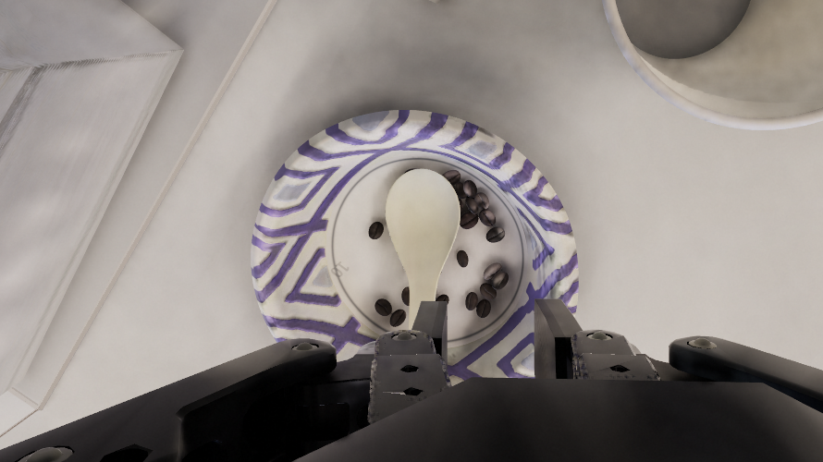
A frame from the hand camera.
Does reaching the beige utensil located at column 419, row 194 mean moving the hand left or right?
Left

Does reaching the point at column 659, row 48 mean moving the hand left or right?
Right

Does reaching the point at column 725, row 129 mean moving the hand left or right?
Right

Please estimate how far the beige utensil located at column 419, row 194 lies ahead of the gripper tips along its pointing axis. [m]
0.119 meters

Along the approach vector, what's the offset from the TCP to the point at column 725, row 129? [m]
0.103 meters

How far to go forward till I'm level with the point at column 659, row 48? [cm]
9.4 centimeters

